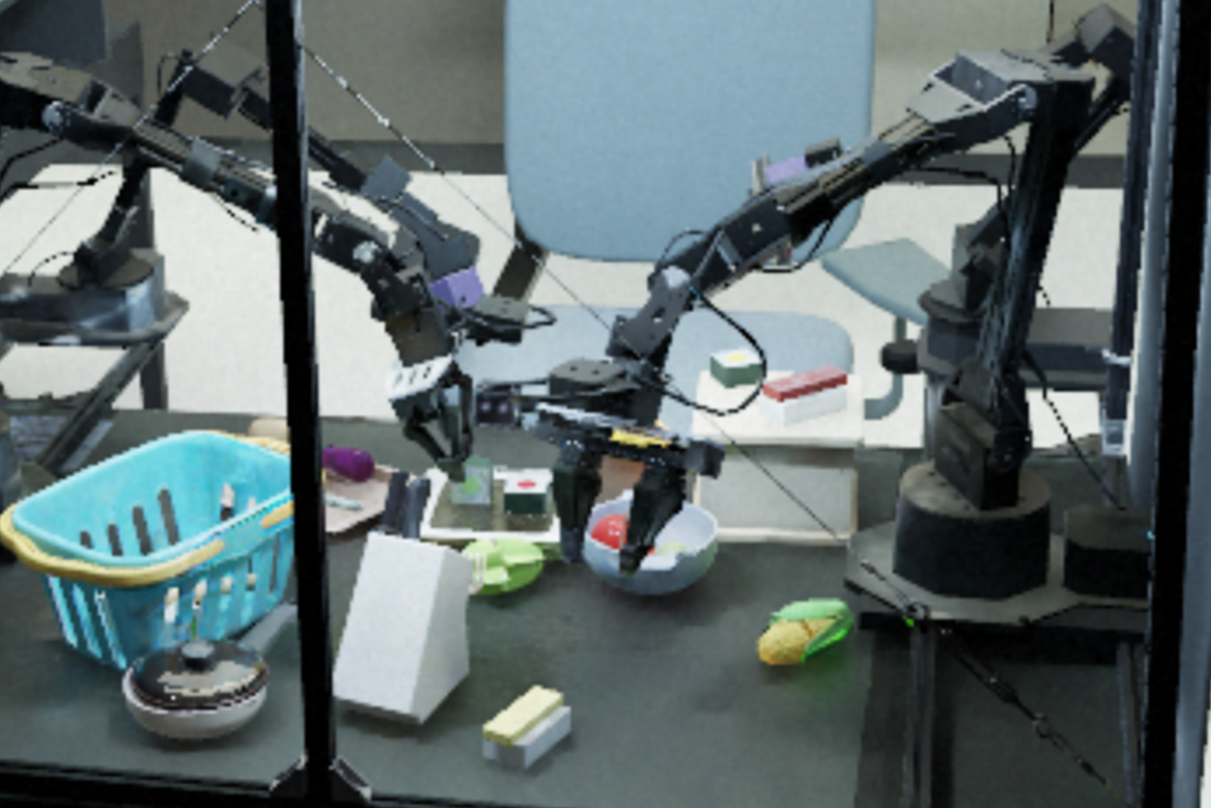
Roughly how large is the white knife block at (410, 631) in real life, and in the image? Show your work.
Actual size ≈ 14.5 cm
Opposite edges: (388, 720), (432, 546)
Size in pixels = √((432 − 388)² + (720 − 546)²) = 179 px
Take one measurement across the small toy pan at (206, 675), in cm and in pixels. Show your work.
Actual size ≈ 11.3 cm
Opposite edges: (130, 675), (269, 675)
Size in pixels = 269 − 130 = 139 px
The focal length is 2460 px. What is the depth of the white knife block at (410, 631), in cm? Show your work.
Distance = focal length × actual size / size in pixels = 2460 × 14.5 / 179 = 199.3 cm
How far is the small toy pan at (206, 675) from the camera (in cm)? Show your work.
Distance = focal length × actual size / size in pixels = 2460 × 11.3 / 139 = 200.0 cm
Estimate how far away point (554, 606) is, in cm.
215.6
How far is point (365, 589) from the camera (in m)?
1.993
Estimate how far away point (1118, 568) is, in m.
2.032
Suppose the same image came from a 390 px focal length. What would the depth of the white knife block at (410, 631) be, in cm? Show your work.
Distance = focal length × actual size / size in pixels = 390 × 14.5 / 179 = 31.6 cm
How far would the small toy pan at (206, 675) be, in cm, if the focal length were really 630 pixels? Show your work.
Distance = focal length × actual size / size in pixels = 630 × 11.3 / 139 = 51.2 cm
